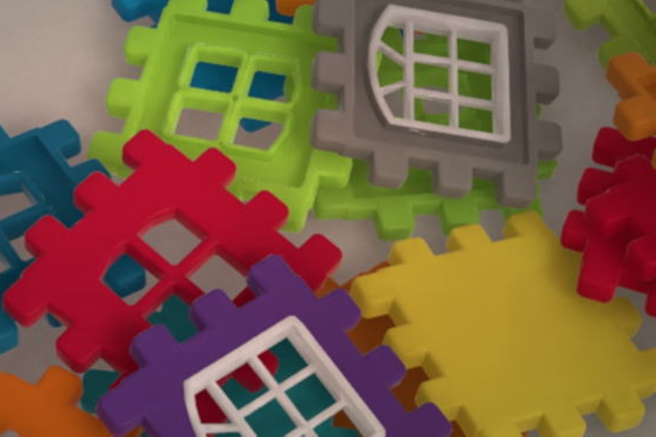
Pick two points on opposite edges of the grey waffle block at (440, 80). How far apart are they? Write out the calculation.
Real span ~ 5.6 cm
Edge pixels: (312, 60), (555, 99)
Span in the image = sqrt((555 - 312)**2 + (99 - 60)**2) = 246 px
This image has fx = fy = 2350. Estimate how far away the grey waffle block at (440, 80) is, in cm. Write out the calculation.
Depth = focal length * real span / span in the image = 2350 * 5.6 / 246 = 53.5 cm
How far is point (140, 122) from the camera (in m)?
0.510
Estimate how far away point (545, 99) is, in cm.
51.4
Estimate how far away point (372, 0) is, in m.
0.515
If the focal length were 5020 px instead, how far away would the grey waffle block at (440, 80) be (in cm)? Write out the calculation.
Depth = focal length * real span / span in the image = 5020 * 5.6 / 246 = 114.3 cm
